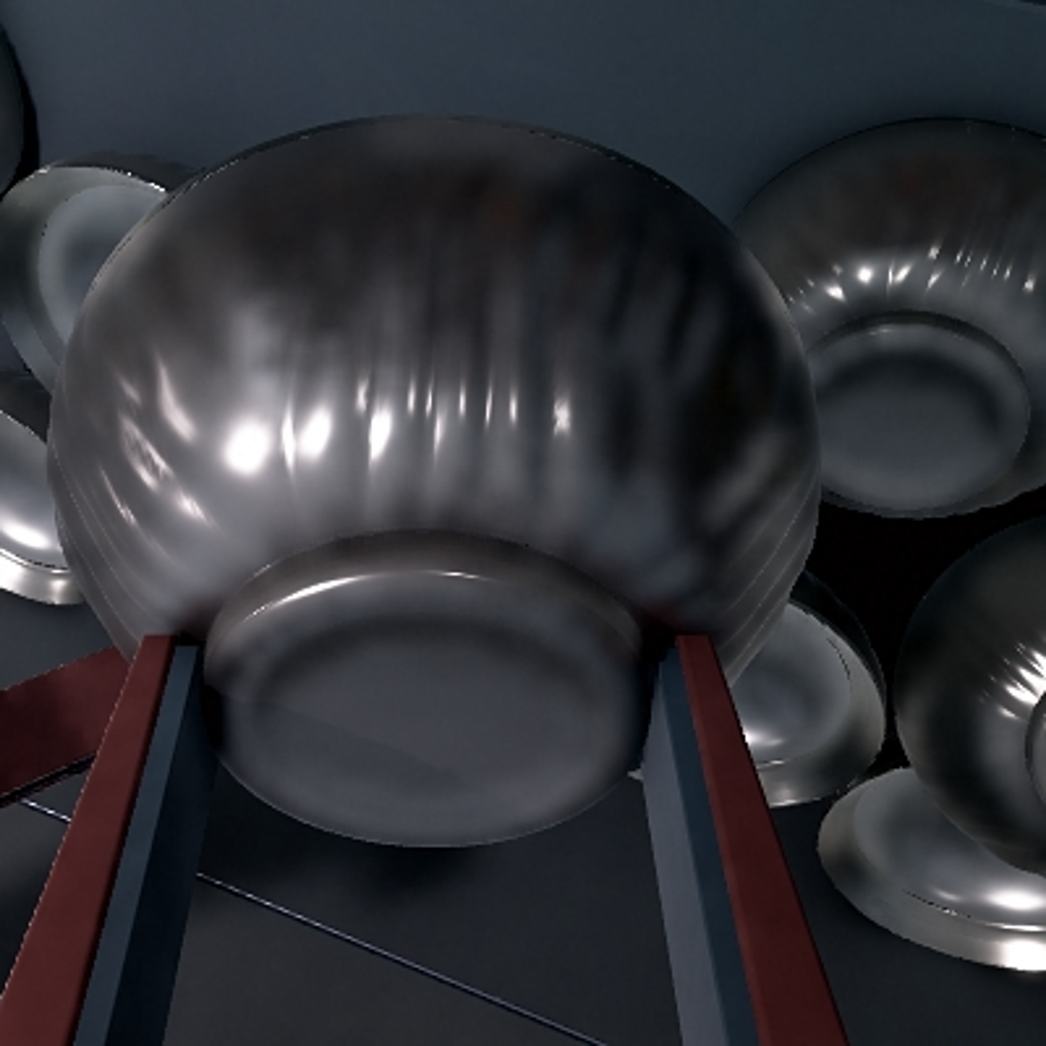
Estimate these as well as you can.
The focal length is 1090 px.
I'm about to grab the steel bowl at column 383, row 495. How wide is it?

82 mm

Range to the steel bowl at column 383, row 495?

121 mm

